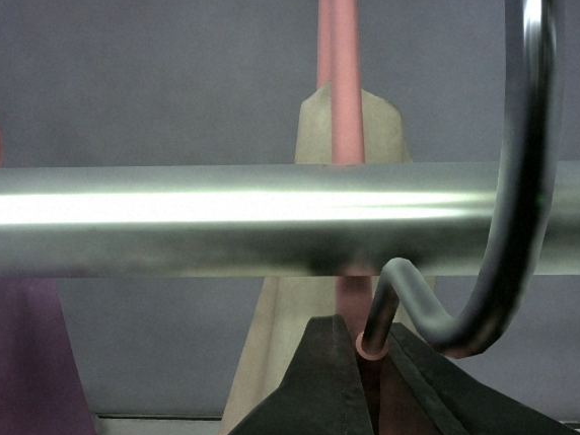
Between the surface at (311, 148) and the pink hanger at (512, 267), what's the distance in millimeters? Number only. 163
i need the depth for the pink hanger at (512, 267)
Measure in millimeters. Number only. 43
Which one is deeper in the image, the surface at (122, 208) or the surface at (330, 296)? surface at (330, 296)
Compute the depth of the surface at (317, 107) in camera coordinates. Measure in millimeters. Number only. 212
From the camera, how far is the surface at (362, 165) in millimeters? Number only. 99
